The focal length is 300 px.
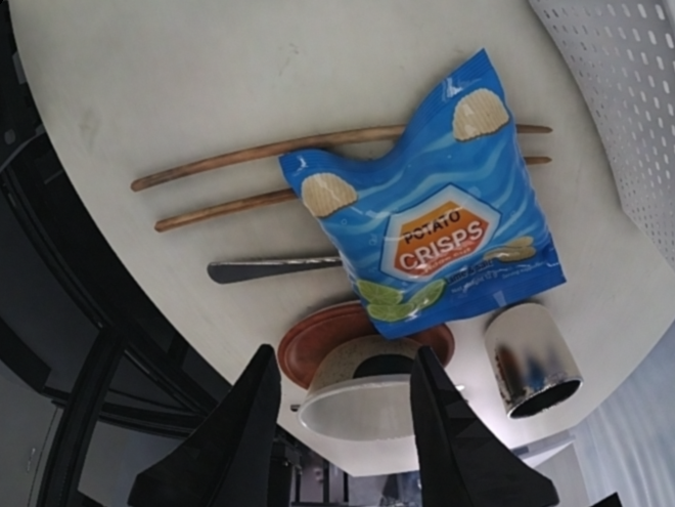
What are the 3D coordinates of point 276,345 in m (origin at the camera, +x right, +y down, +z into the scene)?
(-0.054, 0.080, 0.249)

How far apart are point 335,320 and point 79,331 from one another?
36.9cm

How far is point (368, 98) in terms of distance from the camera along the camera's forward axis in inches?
5.00

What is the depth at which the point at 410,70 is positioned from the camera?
117 millimetres

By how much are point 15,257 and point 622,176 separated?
58.2 centimetres

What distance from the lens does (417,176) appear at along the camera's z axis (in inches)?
4.63

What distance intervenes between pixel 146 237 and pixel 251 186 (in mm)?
90

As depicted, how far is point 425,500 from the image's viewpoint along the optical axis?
0.230 feet

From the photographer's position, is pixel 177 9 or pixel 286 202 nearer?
pixel 177 9

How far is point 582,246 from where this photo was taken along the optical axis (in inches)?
6.99

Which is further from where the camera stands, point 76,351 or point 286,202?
point 76,351

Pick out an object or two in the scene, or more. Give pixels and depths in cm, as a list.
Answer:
- brown wooden utensil [323,140]: 13.4 cm
- shiny silver metal cup [530,364]: 17.1 cm
- white basket [602,54]: 6.7 cm

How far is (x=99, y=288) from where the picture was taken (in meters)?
0.275

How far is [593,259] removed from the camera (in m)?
0.186

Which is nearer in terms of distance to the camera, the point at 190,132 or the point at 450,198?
the point at 450,198

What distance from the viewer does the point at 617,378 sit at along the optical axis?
0.383m

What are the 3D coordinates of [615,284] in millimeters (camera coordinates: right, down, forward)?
(276, 29, 205)

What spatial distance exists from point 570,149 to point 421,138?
0.105 meters
